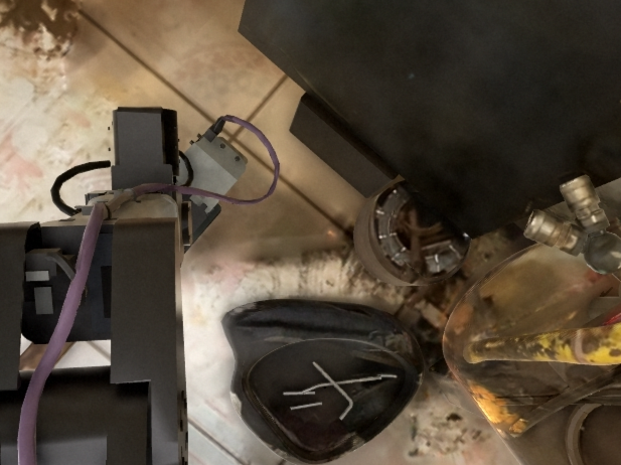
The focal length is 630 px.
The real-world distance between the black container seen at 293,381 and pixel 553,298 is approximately 343 mm.
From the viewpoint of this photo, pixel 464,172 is 595 mm away.
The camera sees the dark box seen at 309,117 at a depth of 703 mm.
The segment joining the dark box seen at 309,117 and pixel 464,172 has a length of 195 mm.
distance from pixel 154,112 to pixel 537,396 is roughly 407 mm
